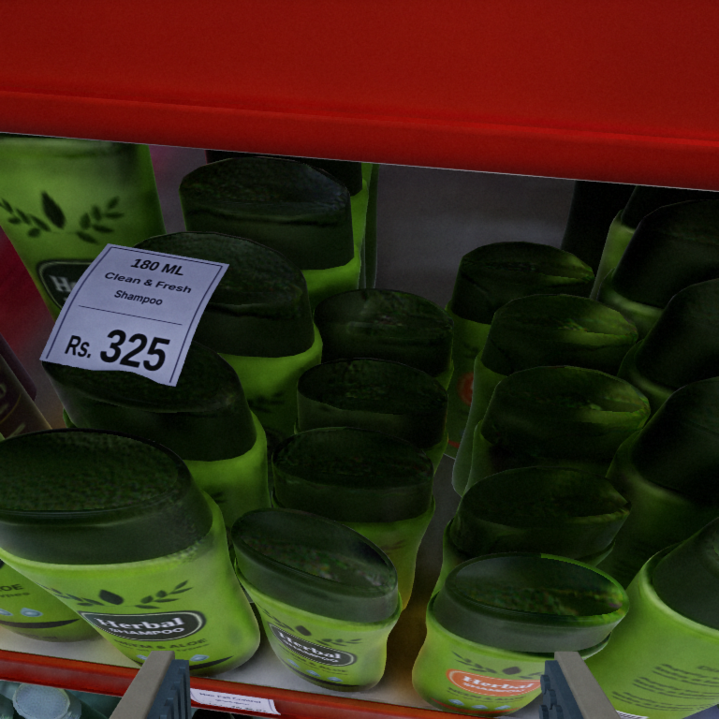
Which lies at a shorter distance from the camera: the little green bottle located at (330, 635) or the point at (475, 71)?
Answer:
The point at (475, 71).
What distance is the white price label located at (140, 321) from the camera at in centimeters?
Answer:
~20.6 cm.
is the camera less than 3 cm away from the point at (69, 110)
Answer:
No.
